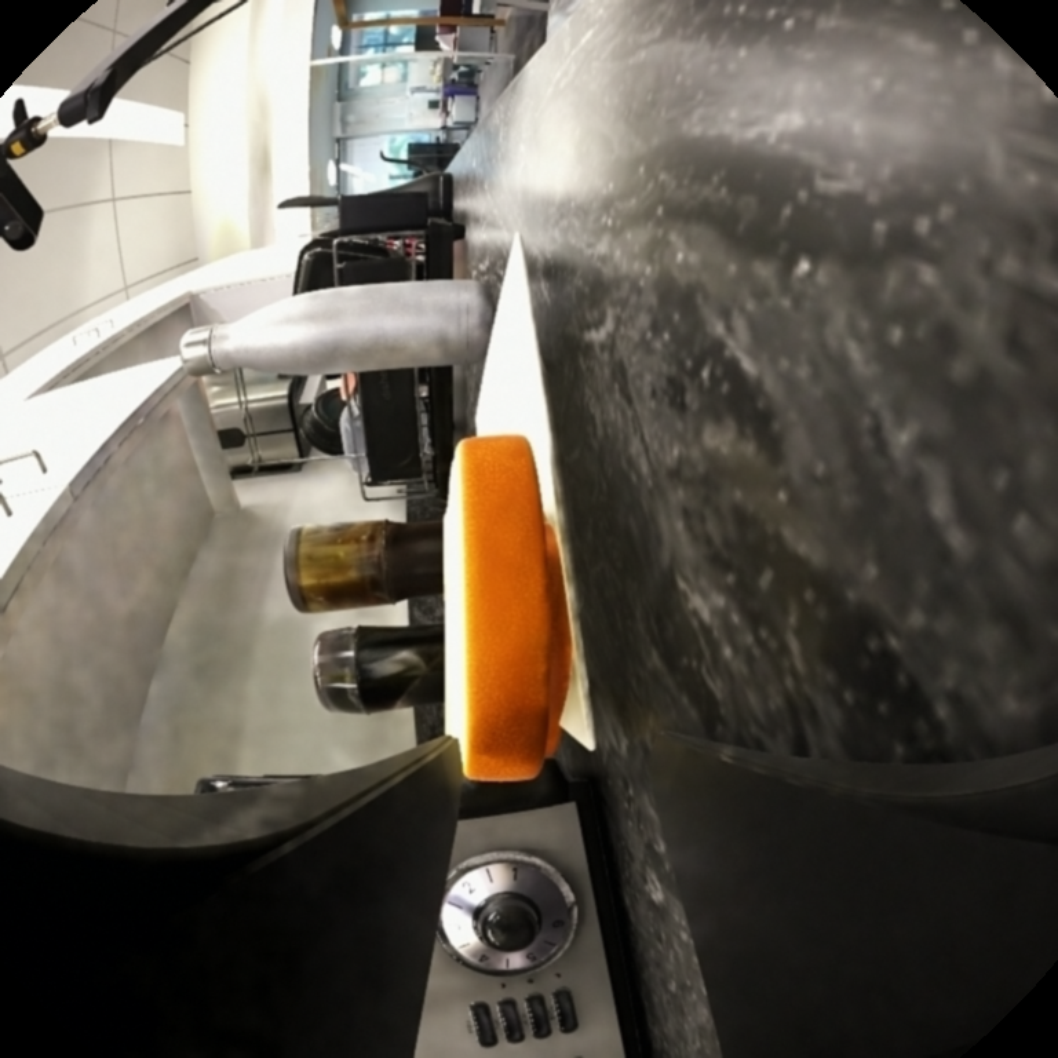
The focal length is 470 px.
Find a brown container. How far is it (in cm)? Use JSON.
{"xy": [398, 564], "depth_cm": 42.9}
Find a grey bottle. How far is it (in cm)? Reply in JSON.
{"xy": [416, 313], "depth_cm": 31.2}
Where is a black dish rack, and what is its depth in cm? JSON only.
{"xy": [378, 404], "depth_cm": 62.1}
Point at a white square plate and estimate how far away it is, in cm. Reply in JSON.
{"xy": [521, 378], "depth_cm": 20.7}
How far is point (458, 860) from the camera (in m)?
0.141
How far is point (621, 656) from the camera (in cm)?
14.2
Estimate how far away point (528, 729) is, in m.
0.097
